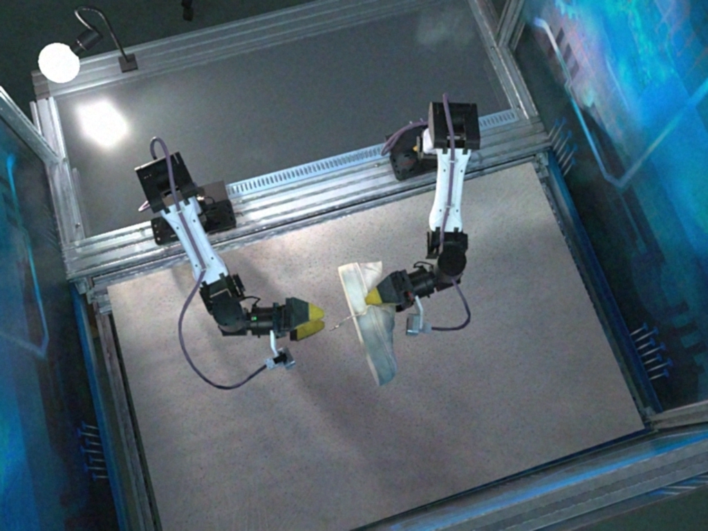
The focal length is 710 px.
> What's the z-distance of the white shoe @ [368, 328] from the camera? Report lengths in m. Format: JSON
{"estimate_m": 1.4}
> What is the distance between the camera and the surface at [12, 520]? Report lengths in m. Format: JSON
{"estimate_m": 1.1}
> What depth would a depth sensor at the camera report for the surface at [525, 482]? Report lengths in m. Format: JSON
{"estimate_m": 1.4}
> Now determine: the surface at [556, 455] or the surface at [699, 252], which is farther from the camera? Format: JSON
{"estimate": "surface at [556, 455]"}
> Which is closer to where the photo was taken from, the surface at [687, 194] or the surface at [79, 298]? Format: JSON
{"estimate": "surface at [687, 194]"}
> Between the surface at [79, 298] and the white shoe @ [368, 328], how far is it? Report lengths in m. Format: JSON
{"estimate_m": 0.8}
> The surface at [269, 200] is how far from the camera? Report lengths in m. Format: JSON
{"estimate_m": 1.8}
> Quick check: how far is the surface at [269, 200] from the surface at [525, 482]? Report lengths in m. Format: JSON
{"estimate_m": 0.9}
